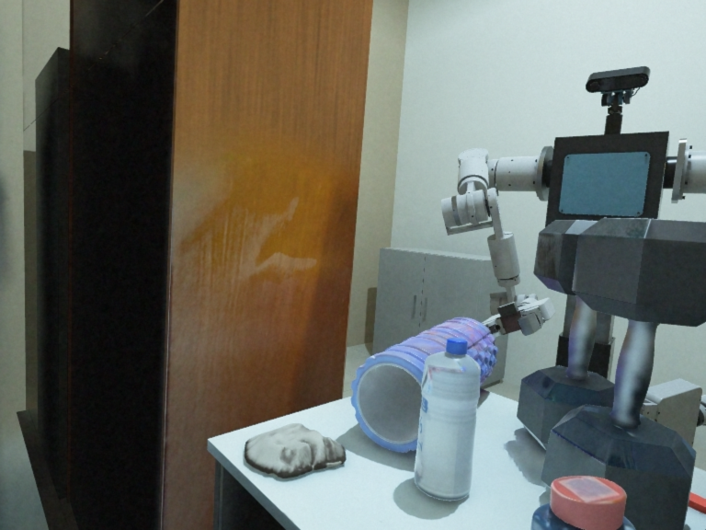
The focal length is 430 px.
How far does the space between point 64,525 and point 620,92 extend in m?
2.249

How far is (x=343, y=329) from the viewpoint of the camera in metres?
0.986

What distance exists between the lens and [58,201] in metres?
1.488

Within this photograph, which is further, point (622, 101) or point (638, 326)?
point (622, 101)

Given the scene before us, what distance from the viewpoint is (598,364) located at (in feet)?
4.187

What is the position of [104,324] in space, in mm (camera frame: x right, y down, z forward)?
(-645, 154, 1125)

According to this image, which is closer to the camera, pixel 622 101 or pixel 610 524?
pixel 610 524

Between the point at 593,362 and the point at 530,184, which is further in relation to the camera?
the point at 530,184

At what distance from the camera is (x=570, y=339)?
0.634m

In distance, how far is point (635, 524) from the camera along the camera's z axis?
0.436m

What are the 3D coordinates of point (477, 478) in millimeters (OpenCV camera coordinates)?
(157, 268, 545)

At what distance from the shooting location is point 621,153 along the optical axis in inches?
47.57

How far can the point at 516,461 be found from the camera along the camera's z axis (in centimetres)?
59.1

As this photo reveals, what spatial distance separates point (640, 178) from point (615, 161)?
79mm

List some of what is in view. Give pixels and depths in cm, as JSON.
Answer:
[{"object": "clear bottle", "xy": [457, 429], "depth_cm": 48.7}]

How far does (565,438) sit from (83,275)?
1.366m

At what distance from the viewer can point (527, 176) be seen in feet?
4.555

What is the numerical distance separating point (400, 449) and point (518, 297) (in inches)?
32.13
